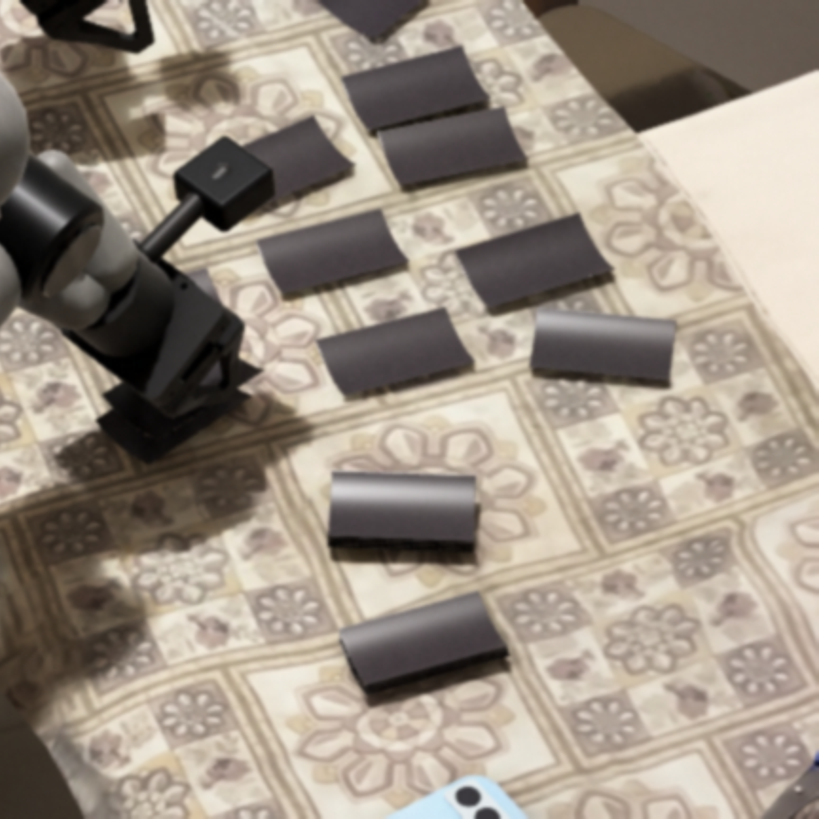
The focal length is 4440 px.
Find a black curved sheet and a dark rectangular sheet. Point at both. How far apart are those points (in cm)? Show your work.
Black curved sheet: at (397, 97), depth: about 273.9 cm
Dark rectangular sheet: at (637, 342), depth: about 259.4 cm
Offset in the image plane: about 20.1 cm
Depth offset = 273.9 - 259.4 = 14.5 cm
Total distance = sqrt(offset in the image plane^2 + depth offset^2) = sqrt(20.1^2 + 14.5^2) = 24.8 cm
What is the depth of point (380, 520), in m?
2.485
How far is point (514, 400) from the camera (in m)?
2.569
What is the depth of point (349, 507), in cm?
249.3
